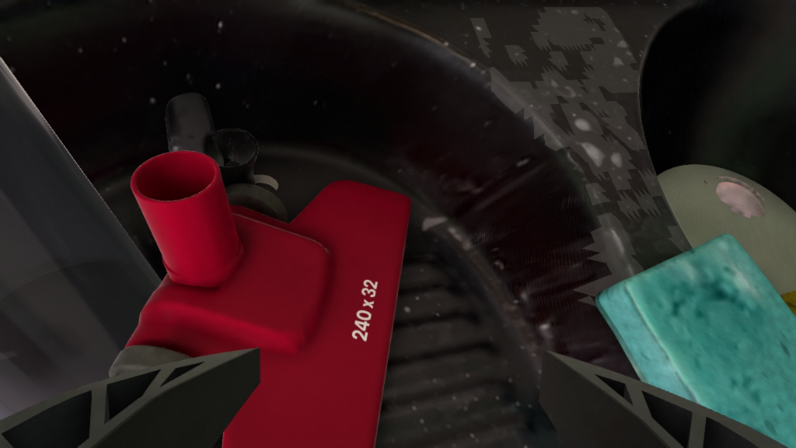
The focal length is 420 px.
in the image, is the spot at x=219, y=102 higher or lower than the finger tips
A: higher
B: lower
A

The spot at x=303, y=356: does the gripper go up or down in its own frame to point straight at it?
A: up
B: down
B

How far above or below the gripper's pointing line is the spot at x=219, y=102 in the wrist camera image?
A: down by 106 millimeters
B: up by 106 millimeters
B

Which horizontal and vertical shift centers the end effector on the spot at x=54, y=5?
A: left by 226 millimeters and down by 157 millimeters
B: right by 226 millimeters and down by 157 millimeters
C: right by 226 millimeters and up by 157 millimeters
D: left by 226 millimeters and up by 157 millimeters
D

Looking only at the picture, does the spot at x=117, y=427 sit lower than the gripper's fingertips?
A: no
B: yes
B

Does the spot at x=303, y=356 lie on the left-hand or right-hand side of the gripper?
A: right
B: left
B

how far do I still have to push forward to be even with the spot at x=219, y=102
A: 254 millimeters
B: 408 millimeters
A

